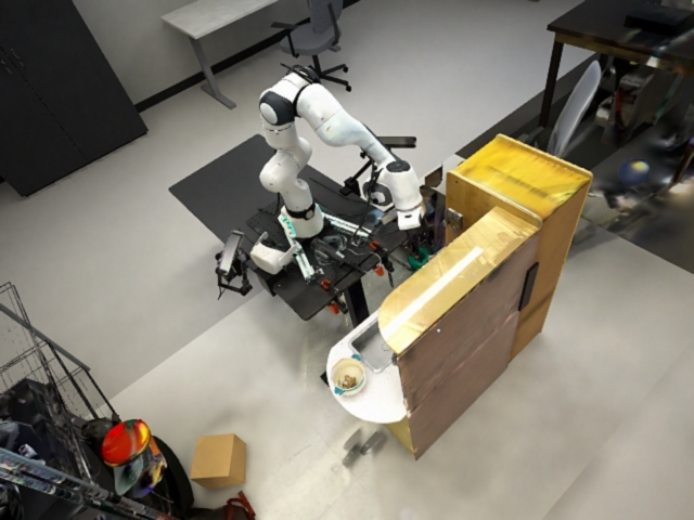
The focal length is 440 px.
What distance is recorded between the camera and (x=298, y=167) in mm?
1623

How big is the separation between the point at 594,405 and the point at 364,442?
3.417 ft

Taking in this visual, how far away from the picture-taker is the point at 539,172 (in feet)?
4.974

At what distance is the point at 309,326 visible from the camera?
247.1cm

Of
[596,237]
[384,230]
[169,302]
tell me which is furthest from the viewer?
[169,302]

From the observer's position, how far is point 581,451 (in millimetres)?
1848

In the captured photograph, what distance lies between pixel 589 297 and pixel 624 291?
0.579 feet

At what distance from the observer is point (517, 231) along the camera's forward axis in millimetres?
1391

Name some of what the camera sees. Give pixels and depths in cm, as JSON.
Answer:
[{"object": "tan cube", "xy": [215, 457], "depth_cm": 191.1}, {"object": "white bowl", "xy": [336, 375], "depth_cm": 163.1}, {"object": "chair", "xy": [579, 108], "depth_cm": 188.2}, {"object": "red plate", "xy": [133, 436], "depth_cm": 157.0}, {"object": "blue ball", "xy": [630, 176], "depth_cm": 264.9}]

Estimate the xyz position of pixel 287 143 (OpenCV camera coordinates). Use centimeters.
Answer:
(-20.3, -40.1, 150.7)

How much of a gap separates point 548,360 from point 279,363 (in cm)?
135.8

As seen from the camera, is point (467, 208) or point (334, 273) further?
point (334, 273)

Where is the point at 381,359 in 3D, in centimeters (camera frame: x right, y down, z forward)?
(13.4, 38.9, 172.2)

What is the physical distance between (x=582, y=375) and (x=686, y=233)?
1.127m

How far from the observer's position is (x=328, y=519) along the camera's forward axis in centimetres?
184.3

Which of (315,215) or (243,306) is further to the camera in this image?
(243,306)

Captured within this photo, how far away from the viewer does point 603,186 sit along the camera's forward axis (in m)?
2.774

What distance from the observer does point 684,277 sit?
227.9cm
